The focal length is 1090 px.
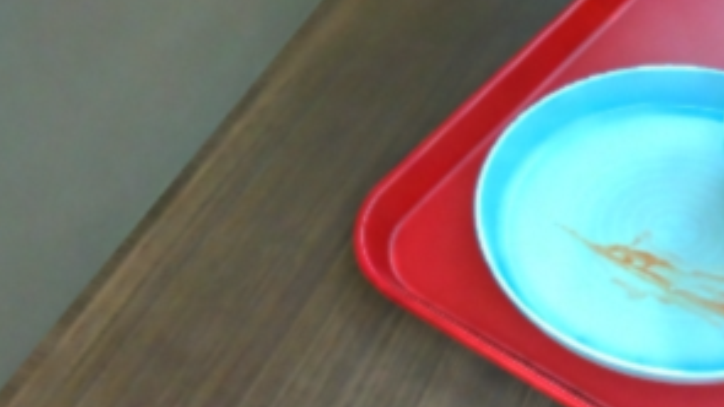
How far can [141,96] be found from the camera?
52.1 centimetres

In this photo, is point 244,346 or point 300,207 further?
point 300,207

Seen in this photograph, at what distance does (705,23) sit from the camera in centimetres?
59.0

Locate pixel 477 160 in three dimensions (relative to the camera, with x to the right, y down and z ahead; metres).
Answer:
(0.057, -0.021, 0.541)

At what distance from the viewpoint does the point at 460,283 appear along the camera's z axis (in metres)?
0.491

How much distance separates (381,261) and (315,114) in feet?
0.379

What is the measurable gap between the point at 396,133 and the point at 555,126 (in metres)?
0.083

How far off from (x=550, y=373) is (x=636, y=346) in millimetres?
38

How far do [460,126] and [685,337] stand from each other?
0.157 meters

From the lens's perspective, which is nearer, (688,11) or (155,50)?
(155,50)

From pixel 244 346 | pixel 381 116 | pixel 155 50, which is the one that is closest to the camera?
pixel 244 346

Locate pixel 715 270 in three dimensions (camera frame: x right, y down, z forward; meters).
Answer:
(0.157, 0.030, 0.473)

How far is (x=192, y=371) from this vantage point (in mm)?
481

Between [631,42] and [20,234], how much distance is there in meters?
0.325

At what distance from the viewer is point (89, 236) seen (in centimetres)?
51.5

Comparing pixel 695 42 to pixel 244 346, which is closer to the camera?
pixel 244 346

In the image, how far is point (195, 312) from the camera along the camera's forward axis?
0.503 metres

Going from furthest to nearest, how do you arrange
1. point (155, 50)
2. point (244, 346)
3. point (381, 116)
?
point (381, 116)
point (155, 50)
point (244, 346)

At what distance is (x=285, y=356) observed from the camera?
48.0cm

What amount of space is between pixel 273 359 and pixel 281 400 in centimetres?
2.2

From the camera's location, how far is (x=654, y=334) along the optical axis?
0.455 metres

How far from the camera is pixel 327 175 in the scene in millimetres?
550

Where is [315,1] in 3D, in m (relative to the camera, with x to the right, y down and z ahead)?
(-0.026, -0.117, 0.641)
